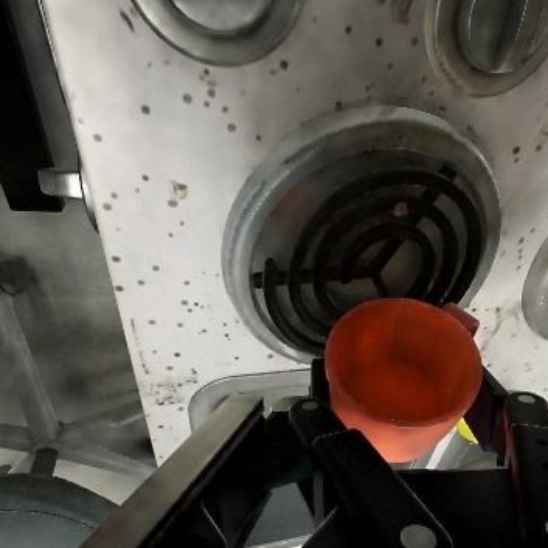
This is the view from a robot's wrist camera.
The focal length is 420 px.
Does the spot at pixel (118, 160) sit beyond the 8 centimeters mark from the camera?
Yes.
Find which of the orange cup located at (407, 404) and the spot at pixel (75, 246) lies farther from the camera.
The spot at pixel (75, 246), it's more distant.
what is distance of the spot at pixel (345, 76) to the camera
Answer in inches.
6.2 inches.
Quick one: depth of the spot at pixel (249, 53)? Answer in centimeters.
That's 14.6 centimeters.
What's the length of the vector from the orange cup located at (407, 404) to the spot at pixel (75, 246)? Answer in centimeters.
Looks like 76.3 centimeters.
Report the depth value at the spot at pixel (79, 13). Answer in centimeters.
It's roughly 14.3 centimeters from the lens.
